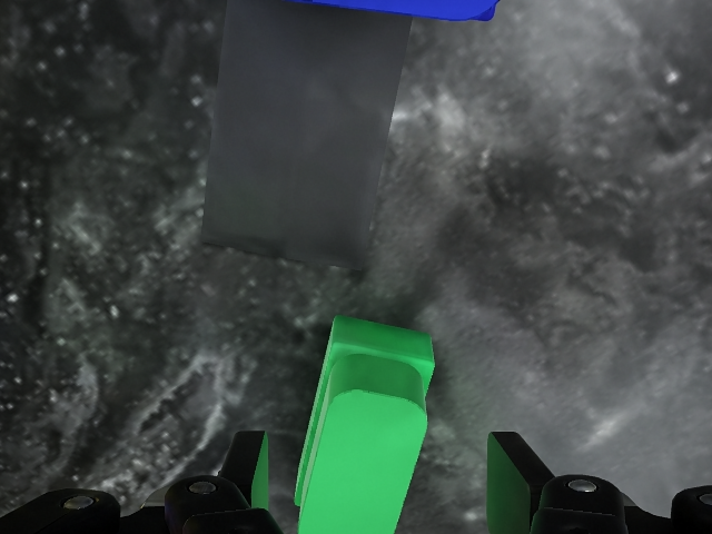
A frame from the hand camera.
Could you estimate how far the green block at x=349, y=404 is from the camera? Tell me briefly.
Close to 21.6 cm.
Camera distance of point x=573, y=387? Answer in a sentence.
That's 25.7 cm.
In the actual world, point x=544, y=236 is how far from point x=639, y=374? Tell me briefly.
Best guess: 5.9 cm.
